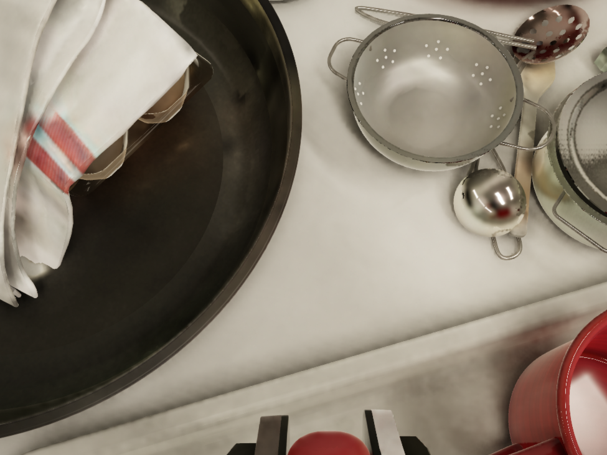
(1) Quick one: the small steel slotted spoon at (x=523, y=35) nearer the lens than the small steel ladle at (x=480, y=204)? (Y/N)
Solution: N
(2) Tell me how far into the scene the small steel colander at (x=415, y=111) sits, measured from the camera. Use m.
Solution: approx. 0.360 metres
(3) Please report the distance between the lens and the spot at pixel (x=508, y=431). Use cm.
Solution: approx. 29.7 centimetres
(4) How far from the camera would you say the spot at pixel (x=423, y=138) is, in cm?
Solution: approx. 35.3 centimetres
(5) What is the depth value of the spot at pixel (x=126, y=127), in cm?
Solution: approx. 27.4 centimetres
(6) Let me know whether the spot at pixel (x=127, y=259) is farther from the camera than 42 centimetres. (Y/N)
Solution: N
